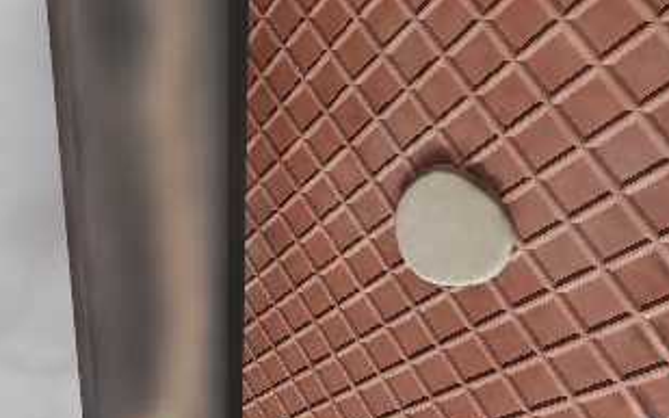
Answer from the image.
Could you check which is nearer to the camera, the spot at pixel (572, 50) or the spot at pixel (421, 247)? spot at pixel (572, 50)
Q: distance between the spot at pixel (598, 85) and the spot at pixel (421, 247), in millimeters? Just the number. 70
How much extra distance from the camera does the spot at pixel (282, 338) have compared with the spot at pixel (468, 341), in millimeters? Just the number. 53
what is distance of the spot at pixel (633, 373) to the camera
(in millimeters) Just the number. 194
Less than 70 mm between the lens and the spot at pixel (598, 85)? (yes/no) No
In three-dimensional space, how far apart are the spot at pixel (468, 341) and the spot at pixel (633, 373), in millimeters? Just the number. 47
